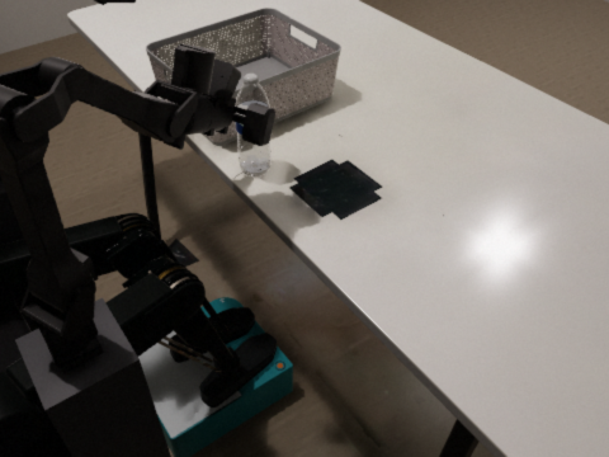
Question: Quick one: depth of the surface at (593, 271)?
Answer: 0.95 m

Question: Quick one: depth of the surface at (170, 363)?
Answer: 1.57 m

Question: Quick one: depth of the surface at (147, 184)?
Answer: 1.85 m

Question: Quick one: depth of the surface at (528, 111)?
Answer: 1.29 m

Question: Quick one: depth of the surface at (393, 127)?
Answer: 1.24 m

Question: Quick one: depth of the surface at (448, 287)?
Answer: 0.92 m

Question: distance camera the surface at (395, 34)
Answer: 1.56 m

